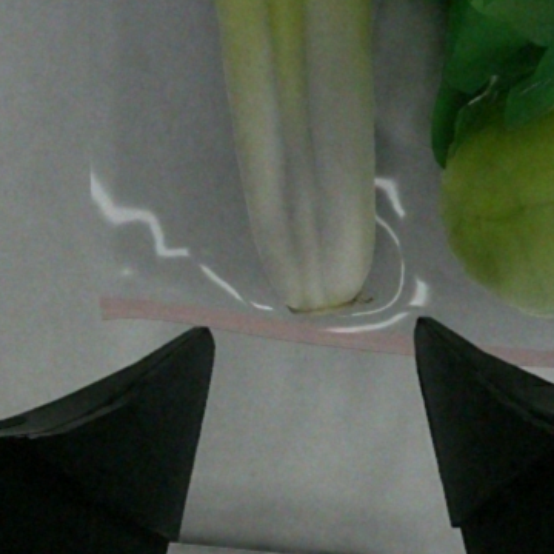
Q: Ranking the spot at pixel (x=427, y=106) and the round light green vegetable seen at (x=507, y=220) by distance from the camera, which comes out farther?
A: My answer is the spot at pixel (x=427, y=106).
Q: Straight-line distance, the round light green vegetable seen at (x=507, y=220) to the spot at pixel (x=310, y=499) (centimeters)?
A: About 24.5 cm.
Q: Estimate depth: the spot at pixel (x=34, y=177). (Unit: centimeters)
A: Depth: 22.1 cm.
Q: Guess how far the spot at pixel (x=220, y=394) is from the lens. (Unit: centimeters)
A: 26.8 cm or so.
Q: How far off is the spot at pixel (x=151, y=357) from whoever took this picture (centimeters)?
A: 11.6 cm from the camera.
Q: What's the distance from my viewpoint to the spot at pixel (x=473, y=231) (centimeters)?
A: That's 14.8 cm.
